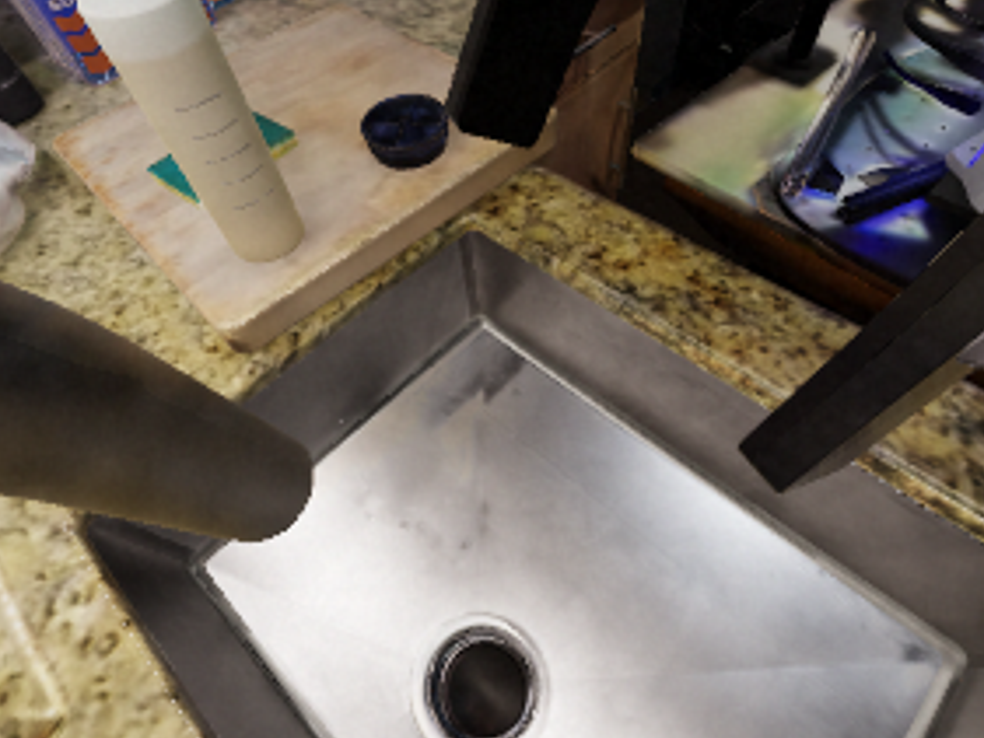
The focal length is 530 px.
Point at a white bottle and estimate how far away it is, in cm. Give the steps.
Position in the image: (190, 92)
Endpoints: (161, 137), (240, 87)
Size in the image = sqrt((240 - 161)^2 + (137 - 87)^2) = 93 px
Real size ≈ 5.9 cm
Distance = focal length * real size / size in the image = 530 * 5.9 / 93 = 33.6 cm
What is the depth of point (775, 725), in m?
0.405
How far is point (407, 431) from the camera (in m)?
0.555
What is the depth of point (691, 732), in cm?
40.8
